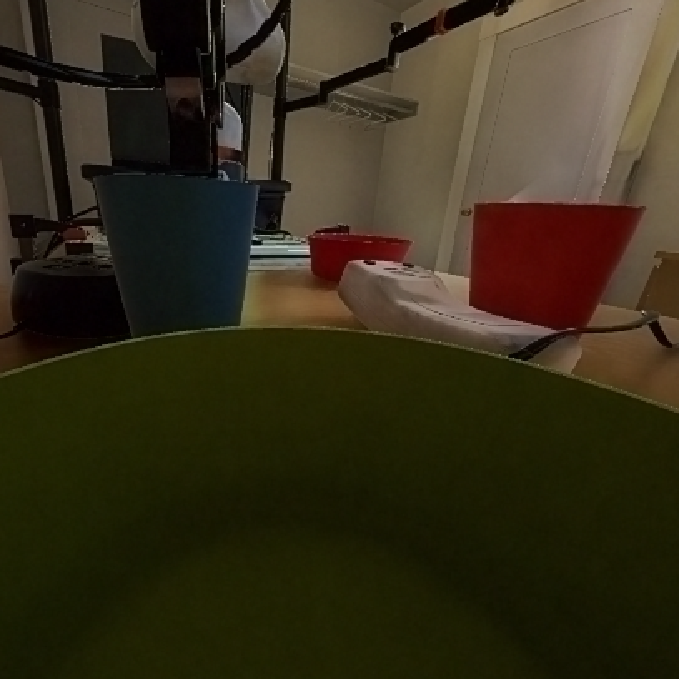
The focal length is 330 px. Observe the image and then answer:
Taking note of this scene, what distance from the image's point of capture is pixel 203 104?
14.5cm

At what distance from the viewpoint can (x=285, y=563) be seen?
0.074 m

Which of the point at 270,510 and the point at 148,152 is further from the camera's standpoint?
the point at 148,152

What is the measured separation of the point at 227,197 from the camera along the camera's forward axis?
122mm

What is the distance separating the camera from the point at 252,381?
0.075m

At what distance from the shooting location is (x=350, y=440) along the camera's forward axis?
8.4cm

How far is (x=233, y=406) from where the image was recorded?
74 mm

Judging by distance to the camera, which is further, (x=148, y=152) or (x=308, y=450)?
(x=148, y=152)

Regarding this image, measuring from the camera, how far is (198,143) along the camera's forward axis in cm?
14.8

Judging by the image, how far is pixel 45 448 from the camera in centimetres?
4.6

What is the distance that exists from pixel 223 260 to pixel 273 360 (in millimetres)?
79

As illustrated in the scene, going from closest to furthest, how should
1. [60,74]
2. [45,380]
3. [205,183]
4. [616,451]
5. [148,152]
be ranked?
[45,380], [616,451], [205,183], [60,74], [148,152]

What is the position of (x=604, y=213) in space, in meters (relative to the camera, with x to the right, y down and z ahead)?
(0.117, -0.063, 0.189)

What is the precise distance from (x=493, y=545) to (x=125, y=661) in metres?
0.071

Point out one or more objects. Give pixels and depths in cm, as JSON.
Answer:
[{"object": "blue cup", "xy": [195, 232], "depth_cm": 11.9}]

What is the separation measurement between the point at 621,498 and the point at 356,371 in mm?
46

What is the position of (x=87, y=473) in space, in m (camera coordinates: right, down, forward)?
(-0.048, 0.024, 0.053)

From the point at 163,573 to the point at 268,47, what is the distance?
2.291 ft
